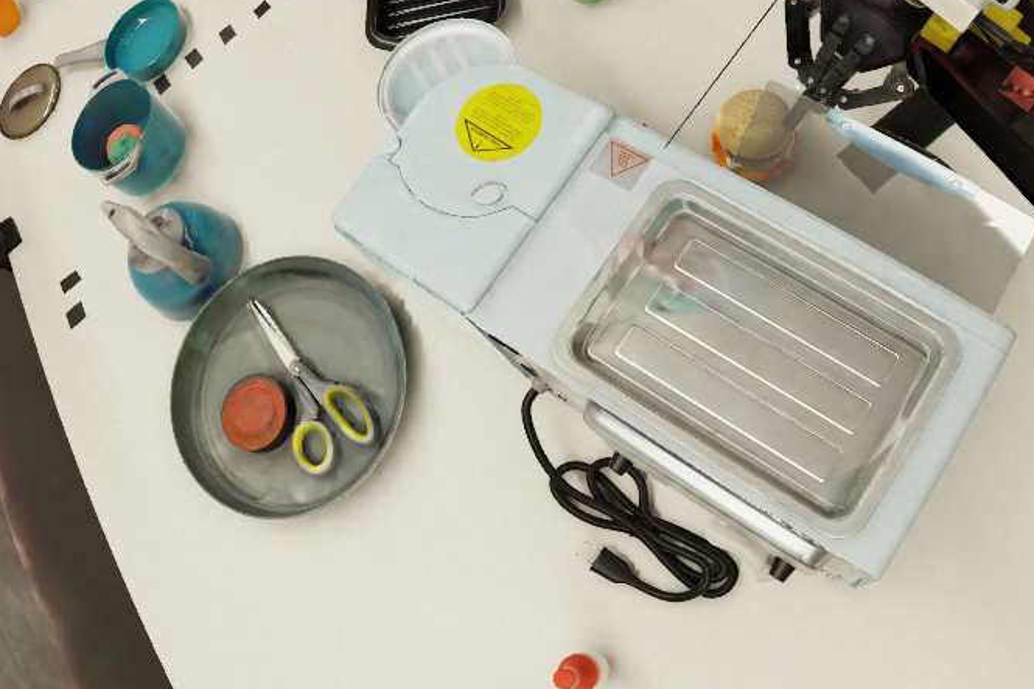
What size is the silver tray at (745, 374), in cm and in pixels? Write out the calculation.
Real span ≈ 22.8 cm
Edge pixels: (608, 257), (912, 447)
Apparent span = √((912 - 608)² + (447 - 257)²) = 358 px
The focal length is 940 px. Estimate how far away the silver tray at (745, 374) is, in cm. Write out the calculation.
Distance from the camera = focal length · real span / apparent span = 940 · 22.8 / 358 = 59.9 cm
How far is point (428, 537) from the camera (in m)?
0.79
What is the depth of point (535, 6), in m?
0.95
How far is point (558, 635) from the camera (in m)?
0.73
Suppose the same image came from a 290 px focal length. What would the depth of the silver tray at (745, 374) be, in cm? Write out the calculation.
Distance from the camera = focal length · real span / apparent span = 290 · 22.8 / 358 = 18.5 cm
